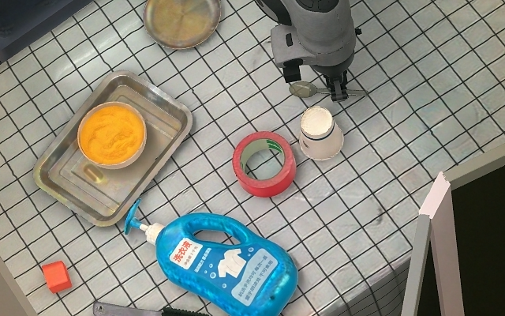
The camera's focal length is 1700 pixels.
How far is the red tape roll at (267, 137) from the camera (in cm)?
278.2
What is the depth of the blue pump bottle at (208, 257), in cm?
270.0
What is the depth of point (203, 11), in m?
2.916
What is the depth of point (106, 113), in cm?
281.8
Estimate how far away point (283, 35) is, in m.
2.636
